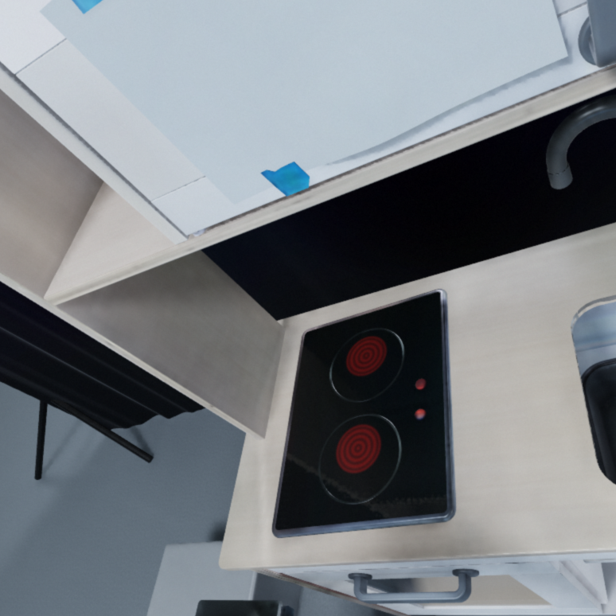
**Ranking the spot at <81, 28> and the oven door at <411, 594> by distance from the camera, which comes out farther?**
The oven door at <411, 594>

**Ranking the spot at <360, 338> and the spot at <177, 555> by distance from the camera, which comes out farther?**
The spot at <177, 555>

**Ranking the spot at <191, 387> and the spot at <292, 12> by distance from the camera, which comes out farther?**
The spot at <191, 387>

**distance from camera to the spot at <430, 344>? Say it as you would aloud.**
Fifty-nine centimetres

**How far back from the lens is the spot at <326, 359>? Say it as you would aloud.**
Sixty-seven centimetres

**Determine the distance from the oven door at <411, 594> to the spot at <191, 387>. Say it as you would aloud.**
Thirty-three centimetres

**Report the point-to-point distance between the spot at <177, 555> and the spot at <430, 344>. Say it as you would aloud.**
Eighty-seven centimetres

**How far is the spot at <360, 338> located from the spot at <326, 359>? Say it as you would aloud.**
Five centimetres

